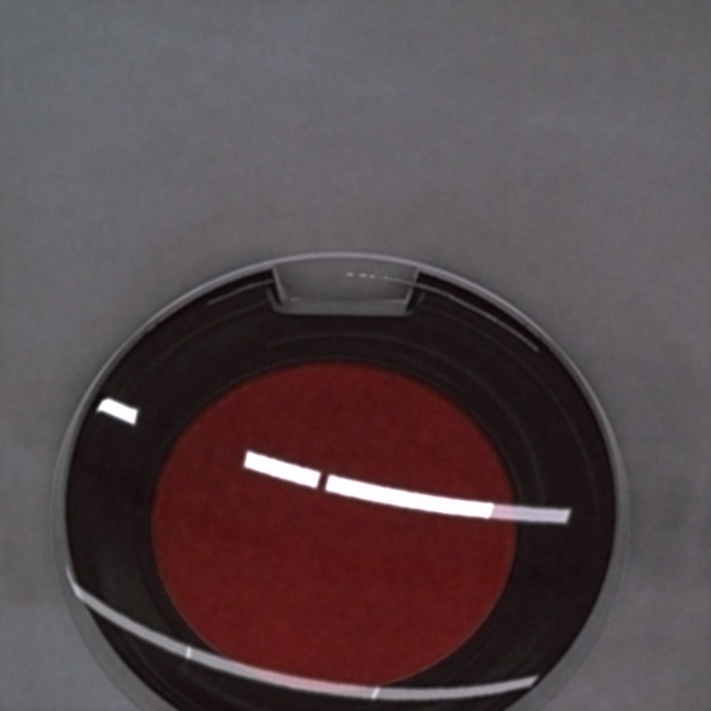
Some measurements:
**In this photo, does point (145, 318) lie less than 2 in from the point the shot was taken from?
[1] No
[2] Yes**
[1]

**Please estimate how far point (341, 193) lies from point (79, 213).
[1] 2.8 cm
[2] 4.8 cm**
[1]

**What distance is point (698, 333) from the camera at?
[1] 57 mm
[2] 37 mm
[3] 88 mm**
[3]

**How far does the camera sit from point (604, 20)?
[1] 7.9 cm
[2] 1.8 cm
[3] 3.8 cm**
[1]

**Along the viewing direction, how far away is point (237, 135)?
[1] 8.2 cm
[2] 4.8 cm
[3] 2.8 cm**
[1]

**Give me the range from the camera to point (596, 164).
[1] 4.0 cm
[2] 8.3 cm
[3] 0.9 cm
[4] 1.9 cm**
[2]

